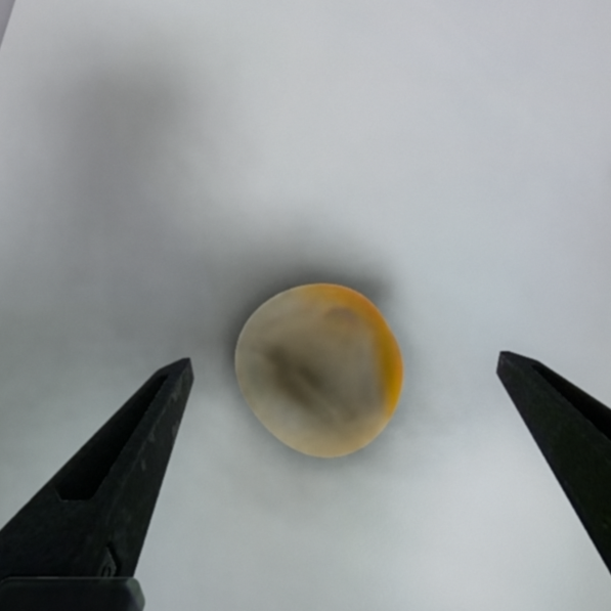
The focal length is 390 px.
the spot at (225, 35) distance from viewpoint (cm):
19
shallower of the spot at (267, 200) and the spot at (267, 346):
spot at (267, 346)
lens-to-spot at (181, 84) distance (cm):
19
the spot at (76, 135) distance from lens (cm):
19
3D dist the spot at (402, 5) to the spot at (267, 200) (cm):
11
closest between the spot at (402, 5) and the spot at (289, 314):
spot at (289, 314)
distance the spot at (267, 346) to the spot at (181, 84) (cm):
14
